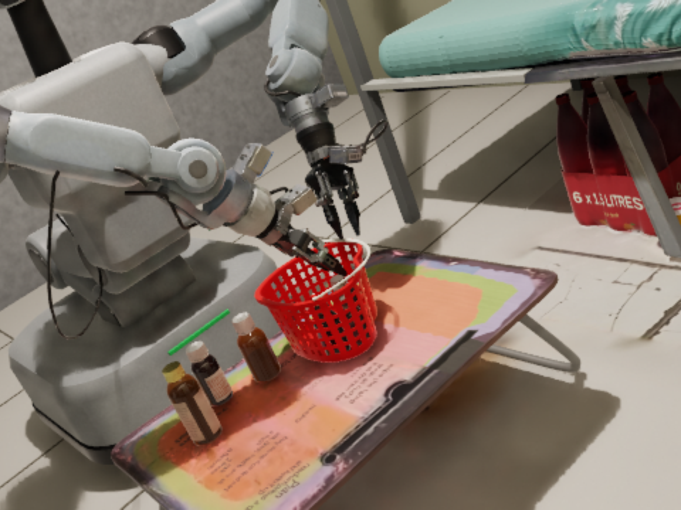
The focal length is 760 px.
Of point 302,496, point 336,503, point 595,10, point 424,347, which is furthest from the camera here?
point 595,10

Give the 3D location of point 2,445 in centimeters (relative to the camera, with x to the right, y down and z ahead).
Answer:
(-86.8, 49.0, 193.1)

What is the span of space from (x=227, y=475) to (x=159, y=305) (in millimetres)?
649

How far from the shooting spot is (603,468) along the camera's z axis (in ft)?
3.954

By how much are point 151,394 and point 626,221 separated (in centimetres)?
111.9

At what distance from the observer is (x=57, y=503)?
63.94 inches

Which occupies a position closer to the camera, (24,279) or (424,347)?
(424,347)

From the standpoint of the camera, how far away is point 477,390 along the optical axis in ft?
4.839

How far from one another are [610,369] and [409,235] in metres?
0.868

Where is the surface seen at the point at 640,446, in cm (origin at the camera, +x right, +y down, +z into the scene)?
(47.1, 30.2, 121.7)

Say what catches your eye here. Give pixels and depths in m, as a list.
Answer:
- brown bottle gold cap (195,407): 1.125 m
- red plastic basket (287,310): 1.197 m
- amber bottle white cap (266,371): 1.242 m

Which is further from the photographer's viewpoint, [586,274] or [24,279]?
[24,279]

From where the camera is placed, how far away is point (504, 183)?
225.8 cm

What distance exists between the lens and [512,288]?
123.4 cm

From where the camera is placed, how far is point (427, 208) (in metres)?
2.290

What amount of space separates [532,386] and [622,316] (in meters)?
0.248

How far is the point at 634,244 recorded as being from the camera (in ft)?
5.681

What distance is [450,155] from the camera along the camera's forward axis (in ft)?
8.569
